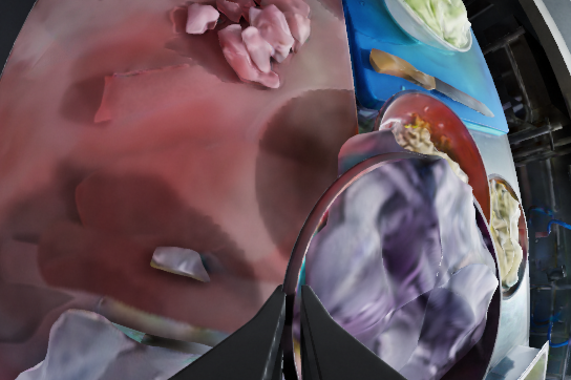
| the diced raw meat located at (233, 34) sideways correction | left 5.0 cm |
| the diced raw meat located at (233, 34) ahead of fingertips along the gripper's axis | 14.6 cm |
| EE vertical move in image to aim at the diced raw meat located at (233, 34) | up |
